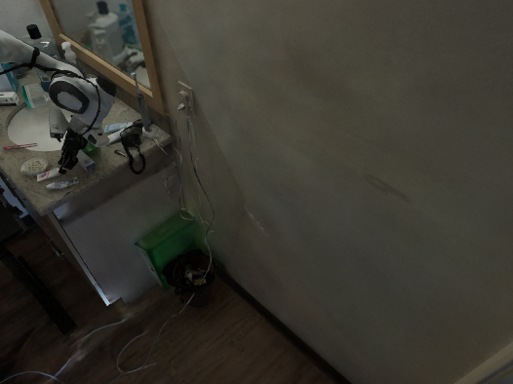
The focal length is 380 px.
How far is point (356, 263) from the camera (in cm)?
111.5
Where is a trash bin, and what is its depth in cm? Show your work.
Location: (183, 272)
Endpoints: (179, 255), (210, 301)
Span in pixels = sqrt((210 - 179)^2 + (301 - 255)^2) = 55 px
True span: about 29.2 cm
Depth = focal length * true span / span in pixels = 380 * 29.2 / 55 = 201.7 cm
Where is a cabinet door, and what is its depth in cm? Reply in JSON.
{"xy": [54, 223], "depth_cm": 135.7}
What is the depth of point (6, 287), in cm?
205.0
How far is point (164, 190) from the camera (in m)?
1.679
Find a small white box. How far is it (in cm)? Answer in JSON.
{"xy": [8, 97], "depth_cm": 158.8}
